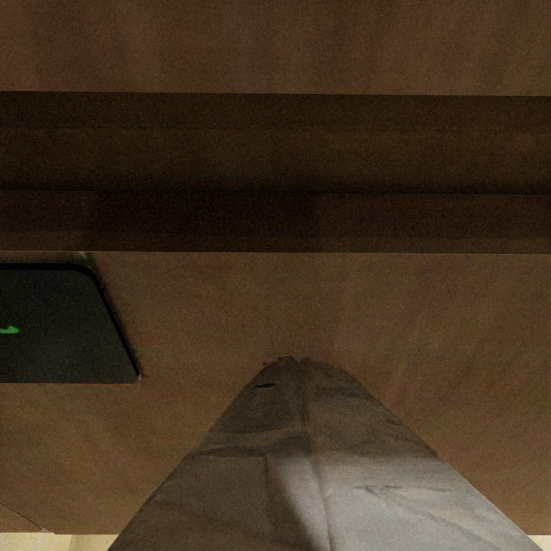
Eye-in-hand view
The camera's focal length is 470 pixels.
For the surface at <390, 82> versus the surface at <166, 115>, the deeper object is the surface at <166, 115>.
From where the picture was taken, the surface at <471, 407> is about 15.0 centimeters away.
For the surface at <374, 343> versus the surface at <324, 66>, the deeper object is the surface at <374, 343>.
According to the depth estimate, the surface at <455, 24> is 6.1 centimeters from the camera.
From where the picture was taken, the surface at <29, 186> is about 10.5 centimeters away.
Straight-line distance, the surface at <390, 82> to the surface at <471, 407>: 11.8 centimeters.
